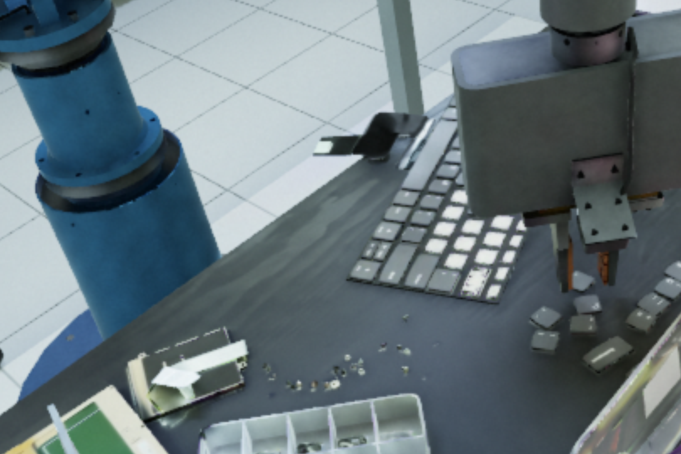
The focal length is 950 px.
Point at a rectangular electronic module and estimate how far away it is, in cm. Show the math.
Pixel: (207, 355)
Opposite edges: (134, 391), (236, 359)
Size in pixels = √((236 - 134)² + (391 - 359)²) = 107 px
Physical size ≈ 6.8 cm
Distance from the camera = focal length · physical size / size in pixels = 950 · 6.8 / 107 = 60.4 cm
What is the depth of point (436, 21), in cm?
246.4
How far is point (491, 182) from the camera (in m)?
0.513
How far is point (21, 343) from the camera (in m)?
1.811
